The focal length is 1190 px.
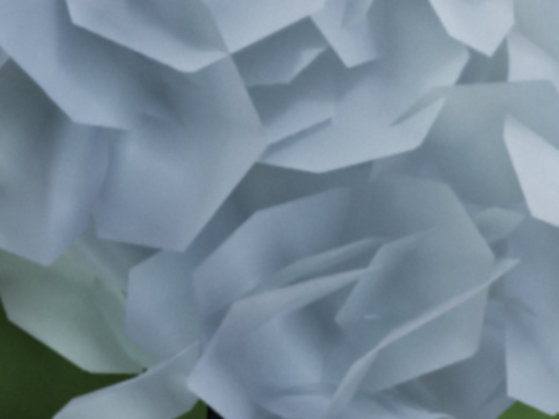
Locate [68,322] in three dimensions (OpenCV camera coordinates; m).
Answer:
(-0.014, 0.007, 0.078)

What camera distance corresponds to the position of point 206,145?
0.055 metres

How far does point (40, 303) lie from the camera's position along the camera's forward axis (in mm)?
78

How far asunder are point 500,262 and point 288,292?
0.041 feet

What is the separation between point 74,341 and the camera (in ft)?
0.255

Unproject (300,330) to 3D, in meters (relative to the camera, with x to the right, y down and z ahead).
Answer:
(0.001, 0.007, 0.065)

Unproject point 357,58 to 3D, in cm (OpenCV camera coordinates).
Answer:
(0.4, -0.7, 5.5)

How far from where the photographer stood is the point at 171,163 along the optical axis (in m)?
0.056

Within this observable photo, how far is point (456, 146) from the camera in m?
0.061

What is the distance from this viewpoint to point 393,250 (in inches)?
2.41

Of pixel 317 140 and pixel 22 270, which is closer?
pixel 317 140

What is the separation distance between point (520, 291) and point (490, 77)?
1.3 cm

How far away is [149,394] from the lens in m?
0.073

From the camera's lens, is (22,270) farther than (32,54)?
Yes

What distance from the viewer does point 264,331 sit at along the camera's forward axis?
63 mm

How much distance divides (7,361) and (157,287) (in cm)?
5.1

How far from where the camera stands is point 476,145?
0.198 feet

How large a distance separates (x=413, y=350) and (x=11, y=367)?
5.9cm
